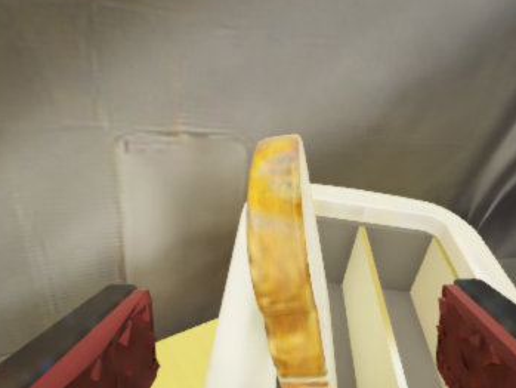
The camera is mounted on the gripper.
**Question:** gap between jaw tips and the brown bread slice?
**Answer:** 0.040 m

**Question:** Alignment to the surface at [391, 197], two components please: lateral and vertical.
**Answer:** right 0.053 m, up 0.001 m

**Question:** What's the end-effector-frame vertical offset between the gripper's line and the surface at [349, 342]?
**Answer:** down 0.066 m

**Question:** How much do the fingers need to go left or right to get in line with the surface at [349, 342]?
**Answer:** right 0.025 m

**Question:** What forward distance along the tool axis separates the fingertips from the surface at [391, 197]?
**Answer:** 0.159 m

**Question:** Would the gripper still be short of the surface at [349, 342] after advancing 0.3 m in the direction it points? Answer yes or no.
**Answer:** no

